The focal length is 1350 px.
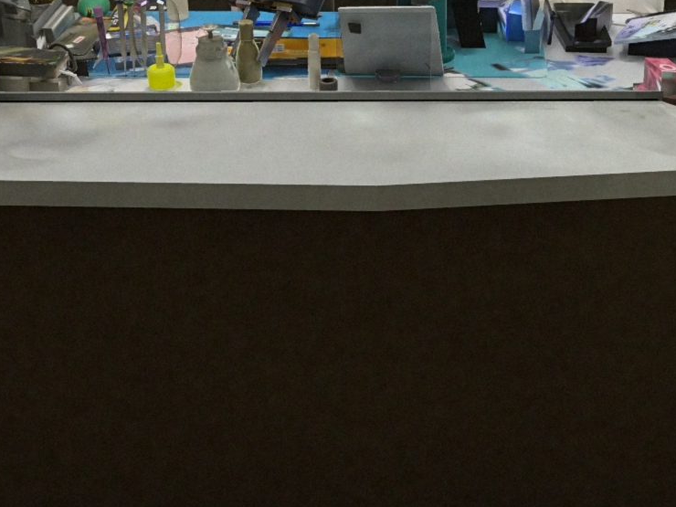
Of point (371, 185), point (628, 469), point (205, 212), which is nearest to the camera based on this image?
point (371, 185)

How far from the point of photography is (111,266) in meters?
1.857

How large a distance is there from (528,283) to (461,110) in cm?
27.0

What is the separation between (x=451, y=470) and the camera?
1968mm

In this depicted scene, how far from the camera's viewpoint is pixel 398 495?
6.560 feet

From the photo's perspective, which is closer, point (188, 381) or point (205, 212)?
point (205, 212)

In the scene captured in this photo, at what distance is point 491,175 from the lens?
170.5cm

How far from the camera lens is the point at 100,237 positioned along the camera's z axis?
183.7 centimetres

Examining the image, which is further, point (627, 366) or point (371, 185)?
point (627, 366)

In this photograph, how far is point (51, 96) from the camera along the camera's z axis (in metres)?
1.962

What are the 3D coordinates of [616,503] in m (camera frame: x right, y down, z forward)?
(0.405, 0.364, 1.968)

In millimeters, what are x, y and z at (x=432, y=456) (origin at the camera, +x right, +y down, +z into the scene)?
(137, 293, 1959)

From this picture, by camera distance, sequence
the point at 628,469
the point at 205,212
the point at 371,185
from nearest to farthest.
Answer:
the point at 371,185 < the point at 205,212 < the point at 628,469

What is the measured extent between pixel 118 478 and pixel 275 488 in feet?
0.771

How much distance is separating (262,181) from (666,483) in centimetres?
74.5

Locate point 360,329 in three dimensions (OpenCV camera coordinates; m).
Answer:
(0.031, 0.104, 1.867)

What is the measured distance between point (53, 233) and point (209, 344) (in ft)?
0.870

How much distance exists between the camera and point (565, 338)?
6.042 ft

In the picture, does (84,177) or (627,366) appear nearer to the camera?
(84,177)

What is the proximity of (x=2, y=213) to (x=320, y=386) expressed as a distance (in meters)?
0.499

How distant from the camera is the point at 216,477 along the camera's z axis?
6.613 ft

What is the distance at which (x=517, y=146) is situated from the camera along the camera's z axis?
1.781 meters

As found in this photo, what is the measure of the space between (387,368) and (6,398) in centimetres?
55.8
